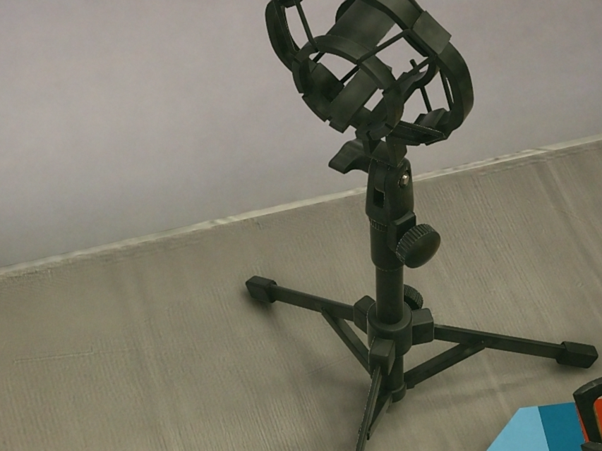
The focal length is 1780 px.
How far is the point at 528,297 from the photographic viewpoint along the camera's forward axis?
100.8 cm

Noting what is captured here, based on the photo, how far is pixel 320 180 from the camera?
3.698ft

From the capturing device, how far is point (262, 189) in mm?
1119

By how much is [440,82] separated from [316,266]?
15.0cm

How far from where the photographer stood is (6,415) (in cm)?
96.8

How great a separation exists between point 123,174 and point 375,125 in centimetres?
34.2

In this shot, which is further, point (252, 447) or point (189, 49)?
point (189, 49)

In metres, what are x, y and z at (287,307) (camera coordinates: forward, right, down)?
(1.011, -0.008, 0.047)

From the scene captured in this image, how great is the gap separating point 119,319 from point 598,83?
0.349 metres

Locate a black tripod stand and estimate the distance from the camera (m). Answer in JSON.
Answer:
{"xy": [389, 311], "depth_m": 0.894}

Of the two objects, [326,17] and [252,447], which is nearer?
[252,447]

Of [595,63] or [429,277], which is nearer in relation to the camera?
[429,277]

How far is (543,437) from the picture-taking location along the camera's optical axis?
2.965 feet

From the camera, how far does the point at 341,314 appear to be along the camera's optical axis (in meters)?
0.946

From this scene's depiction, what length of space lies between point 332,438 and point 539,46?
0.298m

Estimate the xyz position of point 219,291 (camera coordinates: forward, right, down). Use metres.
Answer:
(1.021, -0.046, 0.038)

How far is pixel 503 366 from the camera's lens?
0.976 m

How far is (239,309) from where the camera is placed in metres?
1.011
